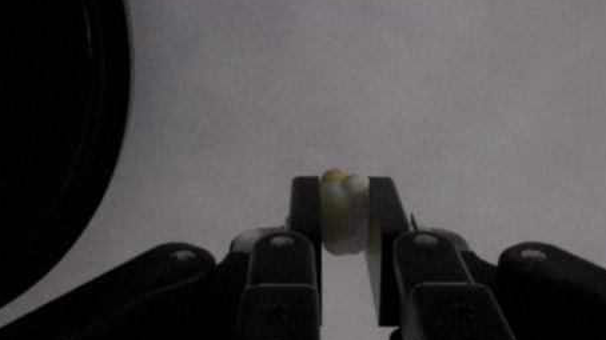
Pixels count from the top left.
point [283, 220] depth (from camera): 23 cm
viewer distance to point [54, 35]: 21 cm
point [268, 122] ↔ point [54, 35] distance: 8 cm
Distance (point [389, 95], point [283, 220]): 6 cm
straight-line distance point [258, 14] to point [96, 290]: 13 cm
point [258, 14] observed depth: 21 cm
